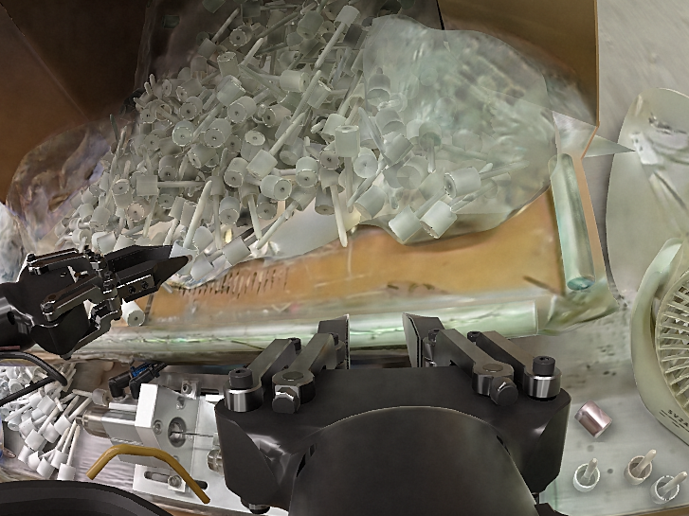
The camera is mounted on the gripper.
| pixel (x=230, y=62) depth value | 47 cm. |
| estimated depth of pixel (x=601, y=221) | 47 cm. |
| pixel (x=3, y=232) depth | 60 cm. |
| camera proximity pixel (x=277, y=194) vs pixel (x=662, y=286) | Pixel (x=662, y=286). |
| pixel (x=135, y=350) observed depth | 43 cm. |
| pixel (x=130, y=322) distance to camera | 44 cm. |
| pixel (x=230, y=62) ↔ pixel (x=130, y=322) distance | 27 cm. |
